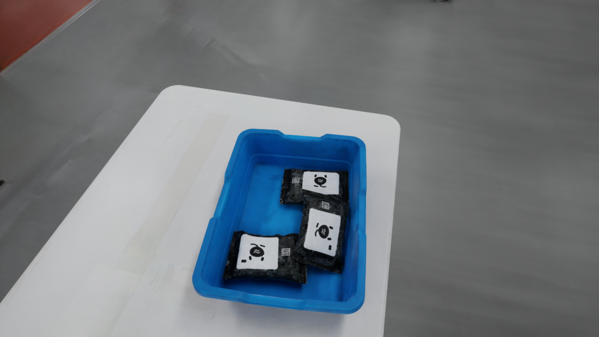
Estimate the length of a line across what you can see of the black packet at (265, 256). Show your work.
True size ~ 7.1 cm
Endpoints: (264, 279), (267, 235)
Size in the image = sqrt((267 - 264)**2 + (279 - 235)**2) = 44 px
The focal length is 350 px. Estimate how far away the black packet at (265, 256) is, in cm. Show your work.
Distance = focal length * true size / size in the image = 350 * 7.1 / 44 = 56.5 cm
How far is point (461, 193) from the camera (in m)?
1.572
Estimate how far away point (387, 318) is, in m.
1.240
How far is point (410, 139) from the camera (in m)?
1.787
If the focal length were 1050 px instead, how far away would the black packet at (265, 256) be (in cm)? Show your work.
Distance = focal length * true size / size in the image = 1050 * 7.1 / 44 = 169.4 cm
